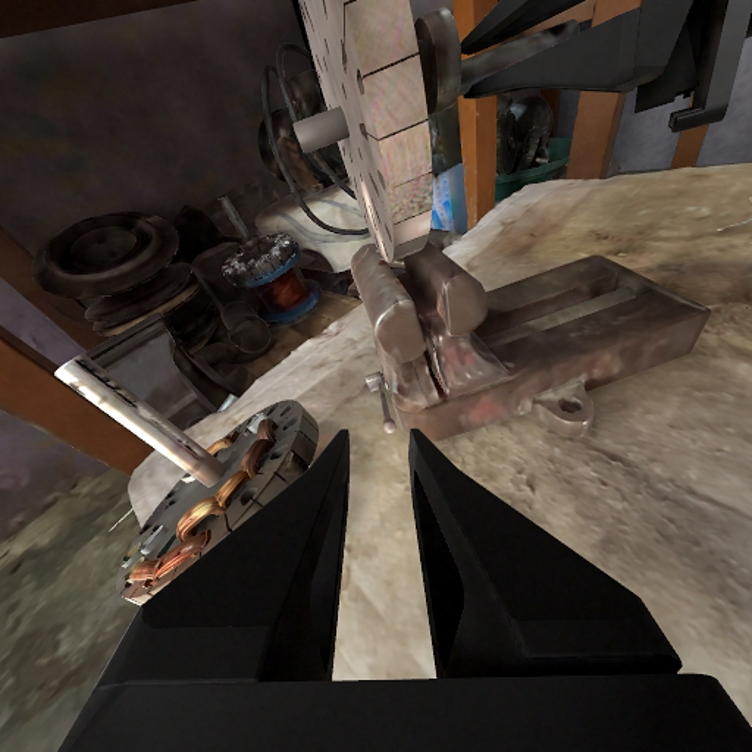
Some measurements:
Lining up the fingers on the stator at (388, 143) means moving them 0.4 centimetres to the right and 9.5 centimetres up.
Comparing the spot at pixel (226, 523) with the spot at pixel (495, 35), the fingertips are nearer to the spot at pixel (226, 523).
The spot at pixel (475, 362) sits 12.4 centimetres from the gripper's fingertips.
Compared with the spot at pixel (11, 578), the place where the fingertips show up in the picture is higher.
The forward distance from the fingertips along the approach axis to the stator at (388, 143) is 4.9 centimetres.
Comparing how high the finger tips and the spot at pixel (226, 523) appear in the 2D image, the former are higher.
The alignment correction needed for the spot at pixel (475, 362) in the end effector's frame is 6.9 centimetres to the right and 2.0 centimetres down.
